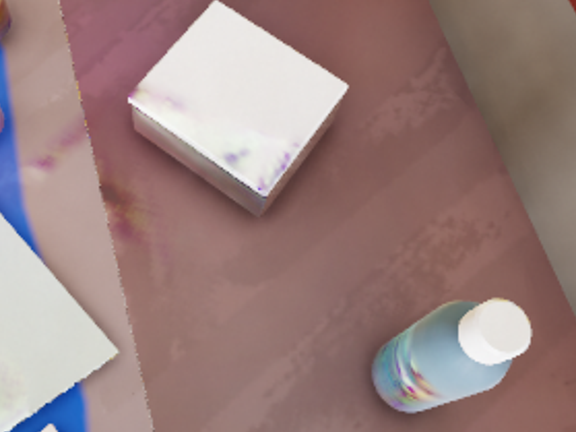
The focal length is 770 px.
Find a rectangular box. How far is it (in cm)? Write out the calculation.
Position in the image: (199, 112)
Edge pixels: (166, 53), (307, 154)
Span in pixels = √((307 − 166)² + (154 − 53)²) = 173 px
Actual span ≈ 12.1 cm
Depth = focal length × actual span ÷ span in pixels = 770 × 12.1 ÷ 173 = 53.9 cm
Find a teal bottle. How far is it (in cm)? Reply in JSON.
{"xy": [442, 364], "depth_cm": 38.2}
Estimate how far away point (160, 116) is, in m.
0.516
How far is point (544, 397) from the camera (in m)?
0.501
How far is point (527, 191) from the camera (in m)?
0.550
